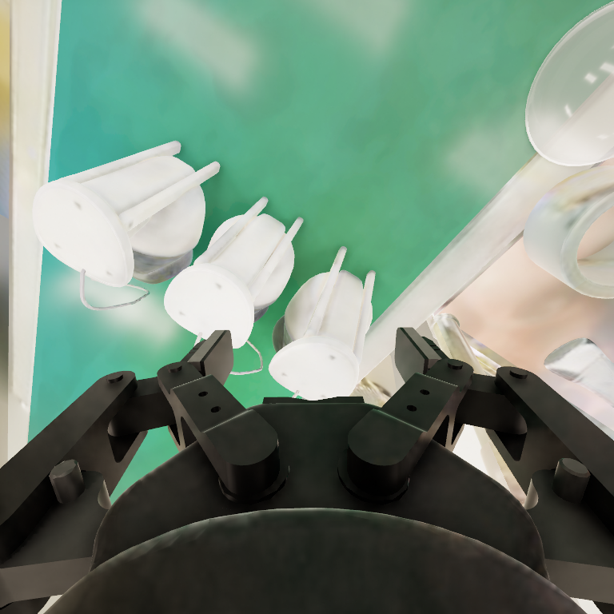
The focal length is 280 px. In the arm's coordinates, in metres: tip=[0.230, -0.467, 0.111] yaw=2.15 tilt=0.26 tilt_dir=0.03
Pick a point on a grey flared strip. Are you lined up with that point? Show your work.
Grey flared strip: pixel (595, 370)
Spot straight below the gripper: (335, 239)
Offset right in the picture ≈ 0.321 m
Offset up in the picture ≈ -0.155 m
Picture right, in the arm's axes = (cos(yaw), sin(yaw)) = (cos(2.15), sin(2.15)) = (-0.547, 0.837)
Picture up, in the arm's axes = (-sin(yaw), cos(yaw)) = (-0.837, -0.547)
Move = offset right × picture right + offset up × picture up = 0.321 × (-0.547, 0.837) + (-0.155) × (-0.837, -0.547) = (-0.046, 0.353) m
Goal = tip + move = (0.230, -0.467) + (-0.046, 0.353) = (0.184, -0.114) m
Length of the move = √((-0.046)² + 0.353²) = 0.356 m
Lined up (within 0.02 m)? 0.356 ≥ 0.02, so no
